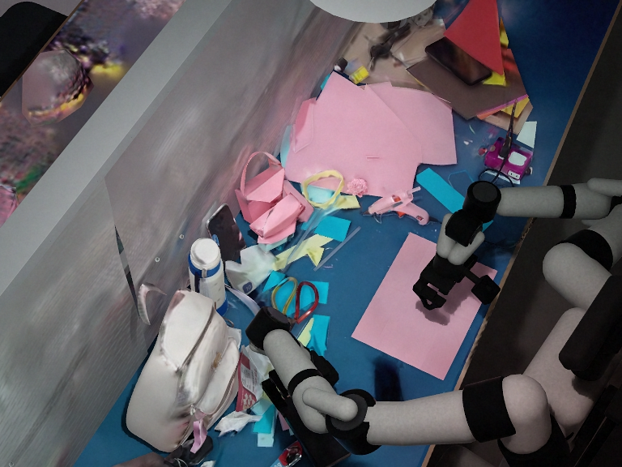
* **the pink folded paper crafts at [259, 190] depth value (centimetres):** 228
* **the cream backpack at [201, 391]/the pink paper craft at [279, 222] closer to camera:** cream backpack
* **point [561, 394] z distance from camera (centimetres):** 165
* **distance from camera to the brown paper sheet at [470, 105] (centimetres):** 258
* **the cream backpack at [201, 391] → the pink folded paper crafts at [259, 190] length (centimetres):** 51
